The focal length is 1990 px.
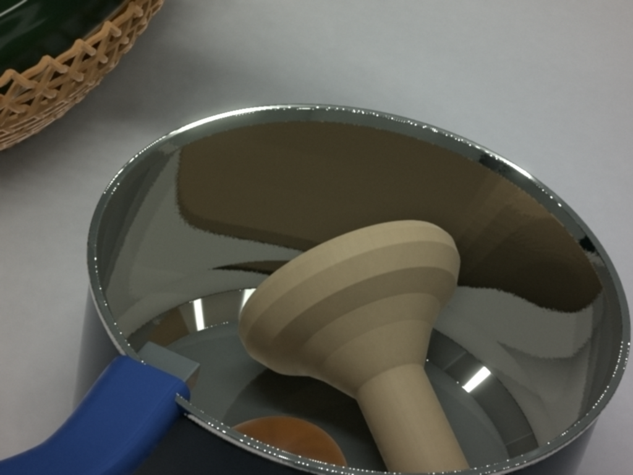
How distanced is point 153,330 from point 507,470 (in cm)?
17.5

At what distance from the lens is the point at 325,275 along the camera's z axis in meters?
0.633

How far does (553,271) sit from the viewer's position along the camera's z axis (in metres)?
0.658

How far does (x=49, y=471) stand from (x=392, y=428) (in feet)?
0.527

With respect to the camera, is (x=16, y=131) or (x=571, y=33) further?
(x=571, y=33)

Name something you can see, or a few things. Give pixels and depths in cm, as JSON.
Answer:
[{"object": "woven tan basket", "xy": [107, 47], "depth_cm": 74.4}, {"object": "beige round mushroom", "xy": [315, 305], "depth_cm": 63.6}]

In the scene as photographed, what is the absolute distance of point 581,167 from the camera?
2.683 feet

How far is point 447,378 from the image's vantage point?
2.308 ft

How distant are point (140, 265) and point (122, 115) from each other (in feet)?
0.456

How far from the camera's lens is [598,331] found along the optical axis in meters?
0.630

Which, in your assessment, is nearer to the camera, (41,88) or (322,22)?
(41,88)

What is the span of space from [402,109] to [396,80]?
0.020 metres

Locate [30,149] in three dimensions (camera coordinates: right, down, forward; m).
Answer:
(-0.110, -0.034, 0.763)

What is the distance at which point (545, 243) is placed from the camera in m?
0.658

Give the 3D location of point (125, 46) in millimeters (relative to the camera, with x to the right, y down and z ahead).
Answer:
(-74, -74, 766)

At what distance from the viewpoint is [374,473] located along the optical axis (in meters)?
0.544

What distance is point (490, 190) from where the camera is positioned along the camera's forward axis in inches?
26.31

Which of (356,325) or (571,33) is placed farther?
(571,33)
